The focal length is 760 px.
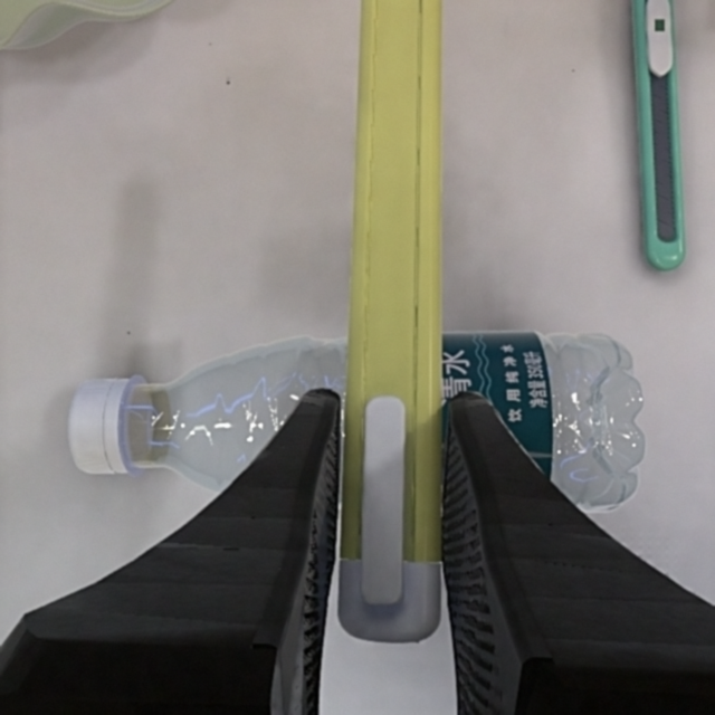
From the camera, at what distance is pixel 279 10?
1.033 ft

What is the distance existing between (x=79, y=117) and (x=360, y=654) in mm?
235

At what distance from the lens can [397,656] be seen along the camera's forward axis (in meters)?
0.26

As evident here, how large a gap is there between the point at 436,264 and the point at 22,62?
10.55 inches

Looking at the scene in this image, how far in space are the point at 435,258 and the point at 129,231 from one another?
0.679 ft

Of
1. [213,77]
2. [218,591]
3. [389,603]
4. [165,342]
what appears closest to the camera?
[218,591]

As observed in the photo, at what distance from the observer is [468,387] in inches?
8.69

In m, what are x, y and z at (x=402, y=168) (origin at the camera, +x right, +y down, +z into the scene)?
(0.007, -0.031, 0.124)

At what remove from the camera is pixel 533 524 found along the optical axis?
79mm

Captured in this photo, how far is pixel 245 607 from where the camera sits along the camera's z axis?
2.38 inches

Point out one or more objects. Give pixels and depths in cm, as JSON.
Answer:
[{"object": "turquoise knife", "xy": [652, 70], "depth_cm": 29.1}, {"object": "yellow knife", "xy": [403, 160], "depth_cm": 12.5}, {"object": "clear water bottle", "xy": [104, 402], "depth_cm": 23.7}]

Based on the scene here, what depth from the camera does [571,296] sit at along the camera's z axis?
11.30 inches

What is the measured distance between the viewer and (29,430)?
11.10 inches

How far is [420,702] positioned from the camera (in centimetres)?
25.9

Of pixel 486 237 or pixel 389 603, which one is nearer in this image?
pixel 389 603

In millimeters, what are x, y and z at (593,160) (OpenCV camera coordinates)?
(93, -78, 298)

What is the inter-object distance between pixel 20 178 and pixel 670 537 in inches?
11.16

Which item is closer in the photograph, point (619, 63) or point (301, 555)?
point (301, 555)
